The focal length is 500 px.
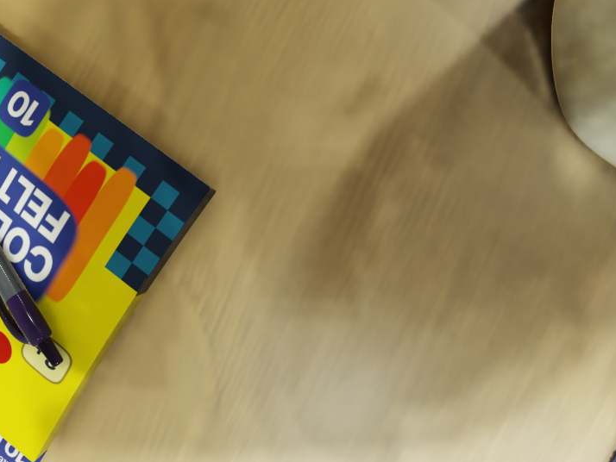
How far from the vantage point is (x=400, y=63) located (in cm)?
19.4

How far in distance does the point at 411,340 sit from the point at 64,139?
0.513 ft

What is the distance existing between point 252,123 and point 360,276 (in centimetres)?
7.2

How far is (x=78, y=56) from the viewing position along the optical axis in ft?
0.621

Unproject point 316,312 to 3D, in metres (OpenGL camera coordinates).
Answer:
(0.003, -0.032, -0.193)

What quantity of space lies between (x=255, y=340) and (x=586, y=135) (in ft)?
0.521

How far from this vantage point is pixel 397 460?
0.194 meters

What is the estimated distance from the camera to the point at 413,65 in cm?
19.4

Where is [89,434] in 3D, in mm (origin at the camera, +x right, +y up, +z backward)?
(-95, -86, -189)

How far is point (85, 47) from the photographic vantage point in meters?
0.189

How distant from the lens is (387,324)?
0.635 ft

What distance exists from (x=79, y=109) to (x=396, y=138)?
0.401 feet

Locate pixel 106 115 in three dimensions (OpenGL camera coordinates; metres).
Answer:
(-0.074, 0.044, -0.174)

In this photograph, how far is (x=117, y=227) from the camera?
174mm

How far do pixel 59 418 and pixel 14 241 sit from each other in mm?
73

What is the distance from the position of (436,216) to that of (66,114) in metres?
0.149

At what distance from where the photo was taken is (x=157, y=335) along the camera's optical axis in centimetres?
19.1

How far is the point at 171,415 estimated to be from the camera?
0.626 feet
